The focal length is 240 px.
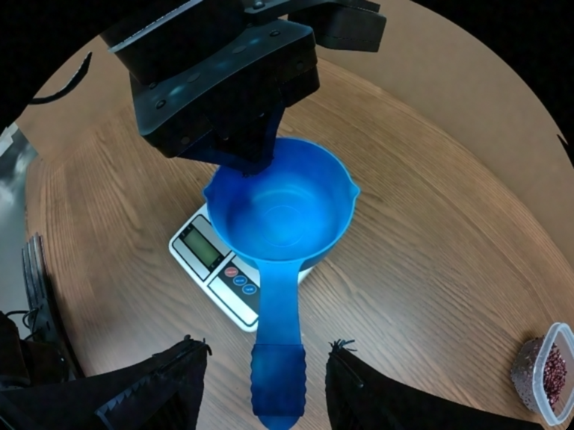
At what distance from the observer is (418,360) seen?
0.222 m

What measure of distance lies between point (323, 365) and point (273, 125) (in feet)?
0.788

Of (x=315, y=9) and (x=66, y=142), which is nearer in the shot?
(x=315, y=9)

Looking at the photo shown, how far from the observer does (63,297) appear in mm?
248

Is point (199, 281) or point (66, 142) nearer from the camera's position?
point (199, 281)

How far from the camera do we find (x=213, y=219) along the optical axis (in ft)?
0.439

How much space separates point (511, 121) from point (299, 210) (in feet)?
1.392

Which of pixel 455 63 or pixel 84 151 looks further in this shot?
pixel 84 151

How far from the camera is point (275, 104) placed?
3.07 inches

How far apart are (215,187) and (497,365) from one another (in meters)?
0.413

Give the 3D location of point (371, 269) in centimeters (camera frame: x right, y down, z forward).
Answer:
(10.3, 6.7, 27.9)

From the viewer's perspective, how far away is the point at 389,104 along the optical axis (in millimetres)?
435

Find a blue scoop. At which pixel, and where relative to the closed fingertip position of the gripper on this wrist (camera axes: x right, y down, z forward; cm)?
[270,228], offset (-0.4, -4.7, 9.4)

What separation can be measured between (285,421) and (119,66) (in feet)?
2.239

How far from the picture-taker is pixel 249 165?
15.4 centimetres

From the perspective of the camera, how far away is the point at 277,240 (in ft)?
0.572

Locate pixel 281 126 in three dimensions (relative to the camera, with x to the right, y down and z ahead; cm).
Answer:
(-1.0, -15.1, 39.4)

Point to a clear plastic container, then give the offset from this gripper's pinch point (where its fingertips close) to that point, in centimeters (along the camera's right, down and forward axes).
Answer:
[525,349], offset (35.8, 14.0, 10.6)

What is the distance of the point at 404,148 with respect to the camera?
375mm
